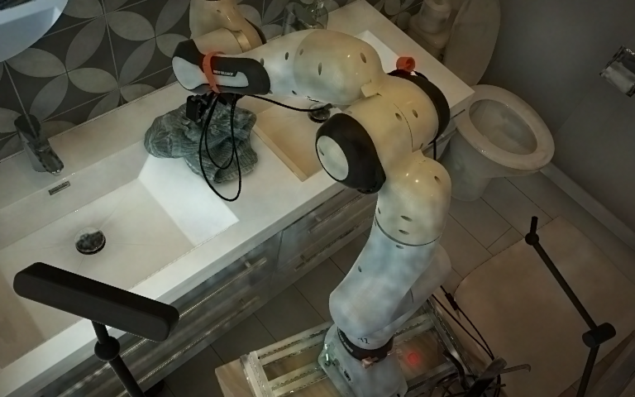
Question: am i right that the chrome tap handle at <26, 126> is further from camera than pixel <523, 231>
Return a boolean.
Answer: false

Question: Of pixel <250, 377> and the drawer at <346, 200>, which is a longer way from the camera?
Answer: the drawer at <346, 200>

Question: Find the depth of pixel <185, 327>. A rough figure will do.
Answer: 141 cm

